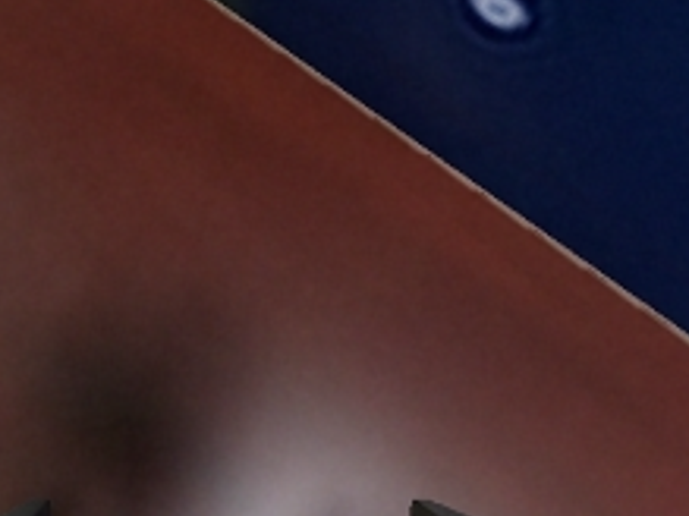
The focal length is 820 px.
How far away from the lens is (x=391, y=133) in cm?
22.3

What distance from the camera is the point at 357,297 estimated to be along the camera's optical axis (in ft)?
0.670

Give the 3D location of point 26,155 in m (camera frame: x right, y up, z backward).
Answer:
(-0.082, 0.027, -0.202)

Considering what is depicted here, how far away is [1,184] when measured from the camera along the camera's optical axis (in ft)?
0.648

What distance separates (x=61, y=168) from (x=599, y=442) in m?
0.144

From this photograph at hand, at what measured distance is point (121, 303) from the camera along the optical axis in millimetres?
192

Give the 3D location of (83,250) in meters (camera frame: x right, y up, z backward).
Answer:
(-0.065, 0.002, -0.195)

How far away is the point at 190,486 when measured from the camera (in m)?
0.180

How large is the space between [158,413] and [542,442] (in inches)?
3.43

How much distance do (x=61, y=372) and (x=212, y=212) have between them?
55mm

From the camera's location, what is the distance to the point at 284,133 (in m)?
0.218

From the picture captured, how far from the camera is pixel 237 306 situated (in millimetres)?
197

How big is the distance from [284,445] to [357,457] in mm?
16

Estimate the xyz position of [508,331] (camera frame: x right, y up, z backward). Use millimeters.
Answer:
(37, -17, -208)

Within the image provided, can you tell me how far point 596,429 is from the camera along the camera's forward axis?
0.666 feet

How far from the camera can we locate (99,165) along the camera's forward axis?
0.205 meters
